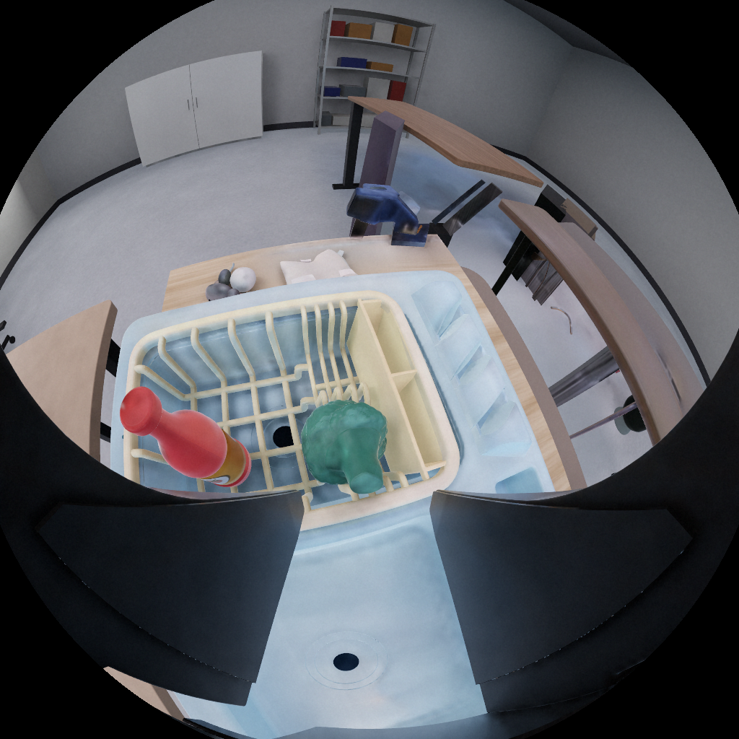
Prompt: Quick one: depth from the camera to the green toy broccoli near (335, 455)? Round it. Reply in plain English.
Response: The distance between the lens and the green toy broccoli near (335, 455) is 5 inches.

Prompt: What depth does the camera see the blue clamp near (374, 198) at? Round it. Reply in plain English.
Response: The blue clamp near (374, 198) has a depth from the camera of 11 inches.

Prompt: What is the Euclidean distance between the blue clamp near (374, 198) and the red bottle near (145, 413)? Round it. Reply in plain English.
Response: Between the blue clamp near (374, 198) and the red bottle near (145, 413), the distance is 13 inches.

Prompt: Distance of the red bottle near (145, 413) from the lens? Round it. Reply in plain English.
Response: The distance between the camera and the red bottle near (145, 413) comes out to 3 inches.

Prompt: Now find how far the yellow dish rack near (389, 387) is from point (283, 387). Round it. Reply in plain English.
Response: The 3D distance between point (283, 387) and the yellow dish rack near (389, 387) comes to 3 inches.

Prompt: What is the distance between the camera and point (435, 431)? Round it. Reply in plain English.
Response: Seen from the camera, point (435, 431) lies at a depth of 6 inches.

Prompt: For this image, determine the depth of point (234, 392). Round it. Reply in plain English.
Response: The camera is separated from point (234, 392) by 8 inches.

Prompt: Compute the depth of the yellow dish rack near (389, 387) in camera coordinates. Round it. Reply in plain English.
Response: Along the camera's viewing axis, the yellow dish rack near (389, 387) is 6 inches out.

